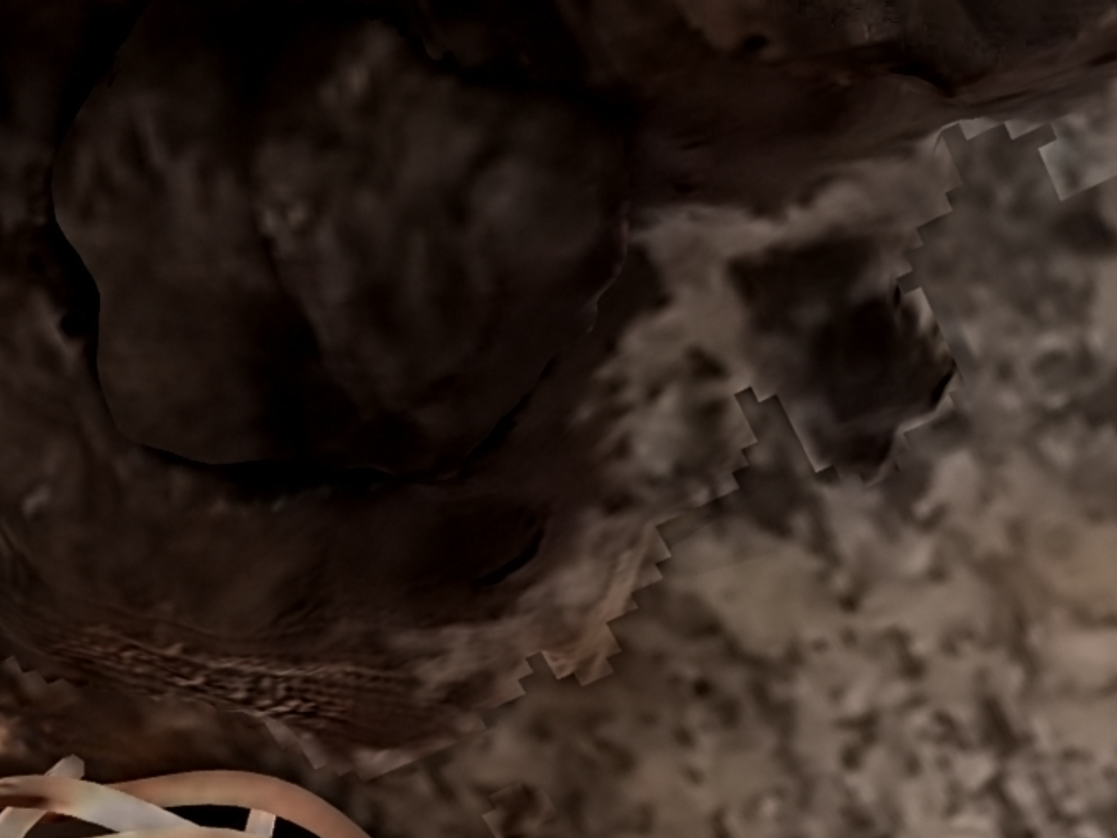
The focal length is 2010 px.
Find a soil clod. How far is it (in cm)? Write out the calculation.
Position in the image: (401, 299)
Opposite edges: (57, 152), (571, 342)
Size in pixels = √((571 - 57)² + (342 - 152)²) = 548 px
Physical size ≈ 5.3 cm
Distance = focal length × physical size / size in pixels = 2010 × 5.3 / 548 = 19.4 cm
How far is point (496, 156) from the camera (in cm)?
17.8
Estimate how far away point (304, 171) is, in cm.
18.5
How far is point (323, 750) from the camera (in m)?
0.25
